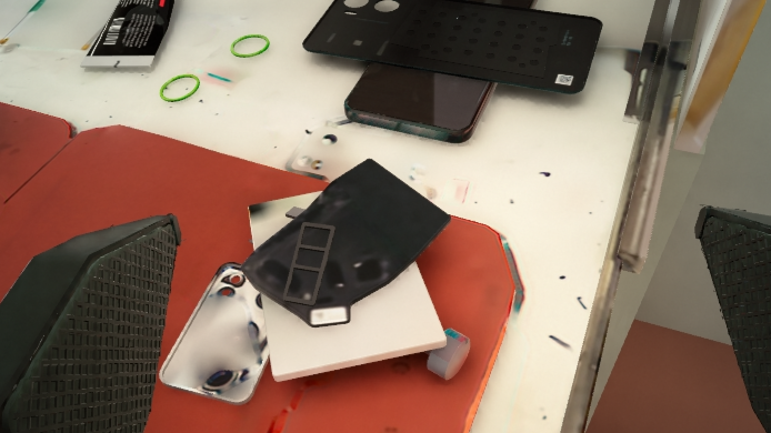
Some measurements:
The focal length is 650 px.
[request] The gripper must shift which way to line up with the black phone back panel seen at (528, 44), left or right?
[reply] Right.
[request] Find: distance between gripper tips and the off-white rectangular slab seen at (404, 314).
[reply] ~13.9 cm.
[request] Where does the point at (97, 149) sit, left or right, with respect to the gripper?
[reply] Left.
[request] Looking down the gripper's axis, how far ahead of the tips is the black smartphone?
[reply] ~24.4 cm.
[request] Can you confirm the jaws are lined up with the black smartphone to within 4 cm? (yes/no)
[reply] No.
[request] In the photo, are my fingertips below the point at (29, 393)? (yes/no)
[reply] No.
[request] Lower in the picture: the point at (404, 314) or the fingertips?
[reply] The point at (404, 314).
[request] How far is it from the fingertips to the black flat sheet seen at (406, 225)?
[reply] ~15.8 cm.
